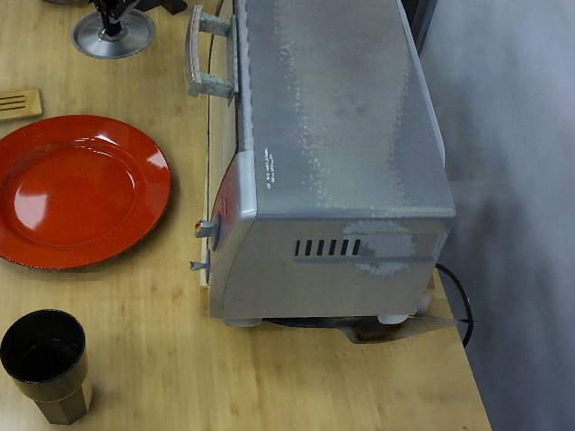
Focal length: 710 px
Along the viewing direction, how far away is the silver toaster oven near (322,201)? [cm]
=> 62.4 centimetres
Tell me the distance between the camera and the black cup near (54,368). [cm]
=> 73.6 centimetres
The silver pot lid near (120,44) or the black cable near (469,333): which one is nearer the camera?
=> the black cable
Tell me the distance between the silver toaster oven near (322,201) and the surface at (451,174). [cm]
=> 75.0 centimetres
